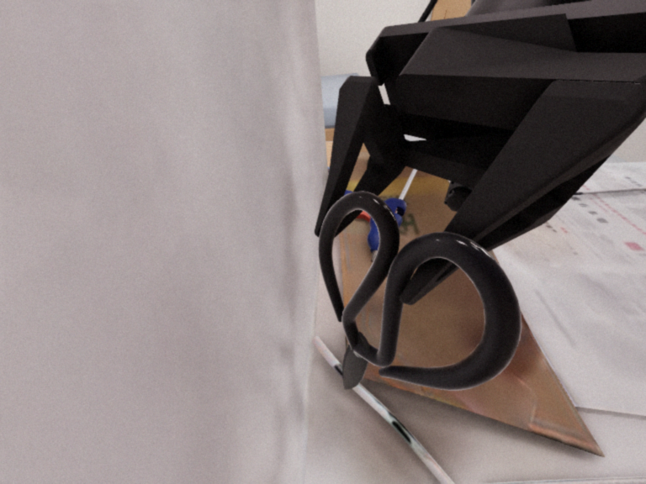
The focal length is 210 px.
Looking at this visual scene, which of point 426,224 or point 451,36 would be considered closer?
point 451,36

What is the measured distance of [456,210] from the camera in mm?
170

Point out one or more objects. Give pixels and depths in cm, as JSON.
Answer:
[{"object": "black scissors", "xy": [469, 259], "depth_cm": 5.9}, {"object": "white paper tube", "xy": [433, 467], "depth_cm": 14.2}]

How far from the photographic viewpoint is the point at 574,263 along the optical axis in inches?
9.88

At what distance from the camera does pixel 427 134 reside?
138mm

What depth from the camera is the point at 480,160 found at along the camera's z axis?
10.4 centimetres

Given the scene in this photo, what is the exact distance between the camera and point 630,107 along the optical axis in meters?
0.05

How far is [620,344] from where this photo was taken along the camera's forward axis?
192 millimetres

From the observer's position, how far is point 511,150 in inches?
2.40

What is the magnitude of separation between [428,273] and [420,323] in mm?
156

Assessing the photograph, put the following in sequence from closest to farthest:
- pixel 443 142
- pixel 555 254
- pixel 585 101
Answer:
pixel 585 101 < pixel 443 142 < pixel 555 254

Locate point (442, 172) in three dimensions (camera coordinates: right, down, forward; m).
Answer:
(0.072, -0.042, 0.126)

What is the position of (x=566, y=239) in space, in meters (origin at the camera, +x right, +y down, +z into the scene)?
(0.321, -0.004, 0.277)

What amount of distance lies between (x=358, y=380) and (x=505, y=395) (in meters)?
0.13

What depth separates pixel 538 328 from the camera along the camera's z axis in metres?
0.21

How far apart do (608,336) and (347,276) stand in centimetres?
24.9

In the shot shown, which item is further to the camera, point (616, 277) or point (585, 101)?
point (616, 277)

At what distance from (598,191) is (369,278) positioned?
0.47 m
